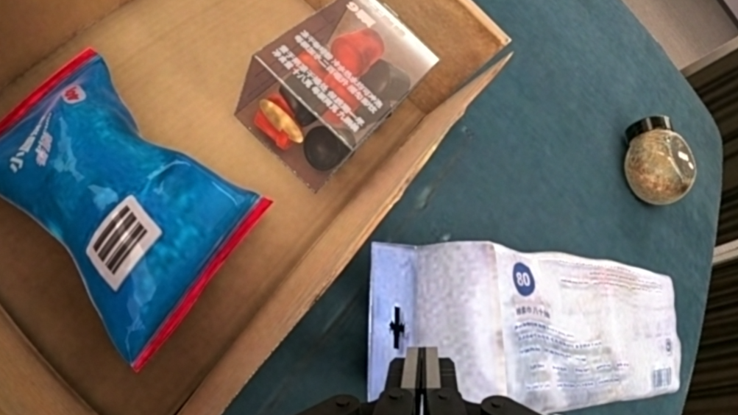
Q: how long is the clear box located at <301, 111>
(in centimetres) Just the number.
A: 13.2
